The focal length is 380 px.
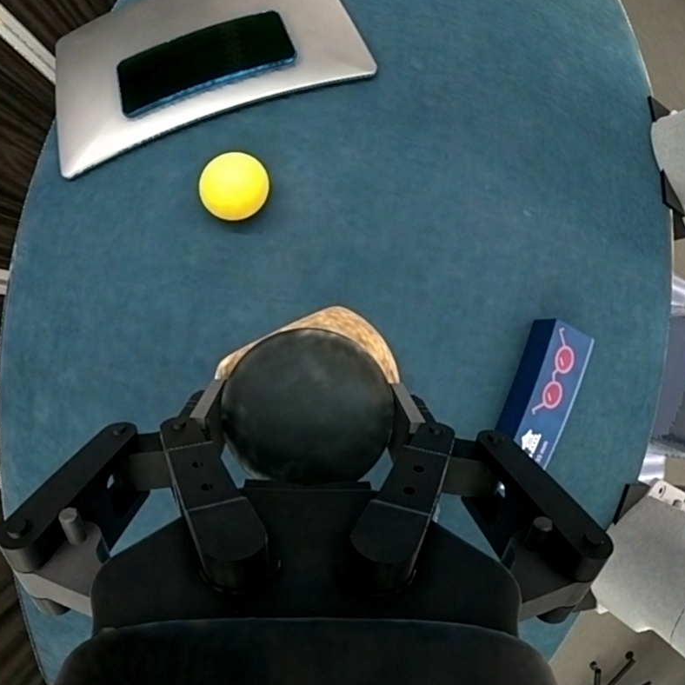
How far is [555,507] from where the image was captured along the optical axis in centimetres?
7.5

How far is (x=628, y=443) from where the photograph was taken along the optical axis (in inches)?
12.61

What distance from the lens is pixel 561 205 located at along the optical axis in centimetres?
30.6

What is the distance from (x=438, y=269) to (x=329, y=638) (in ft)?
0.962

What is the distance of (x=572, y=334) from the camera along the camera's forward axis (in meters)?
0.269

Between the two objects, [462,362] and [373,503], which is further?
[462,362]

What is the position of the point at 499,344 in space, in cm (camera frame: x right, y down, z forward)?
(13.3, 0.1, 30.1)

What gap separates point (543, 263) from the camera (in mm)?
304

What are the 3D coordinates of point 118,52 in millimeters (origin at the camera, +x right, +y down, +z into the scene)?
(-211, -293, 248)

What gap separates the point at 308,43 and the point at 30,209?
0.996ft

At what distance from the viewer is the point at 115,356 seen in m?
0.270

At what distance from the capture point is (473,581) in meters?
0.057

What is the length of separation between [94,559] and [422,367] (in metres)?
0.265

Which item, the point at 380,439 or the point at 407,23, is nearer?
the point at 380,439

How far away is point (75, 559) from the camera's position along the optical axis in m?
0.056

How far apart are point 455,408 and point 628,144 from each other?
0.384 m
